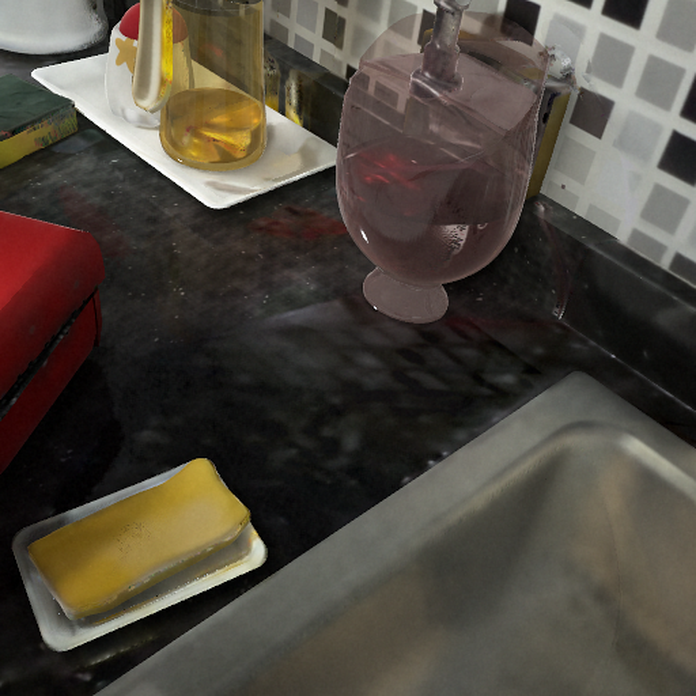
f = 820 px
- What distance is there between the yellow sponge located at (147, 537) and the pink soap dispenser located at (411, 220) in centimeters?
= 22.2
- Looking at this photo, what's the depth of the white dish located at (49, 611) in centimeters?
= 33.9
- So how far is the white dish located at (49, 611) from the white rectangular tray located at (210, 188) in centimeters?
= 34.0
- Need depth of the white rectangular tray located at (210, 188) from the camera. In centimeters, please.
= 59.3
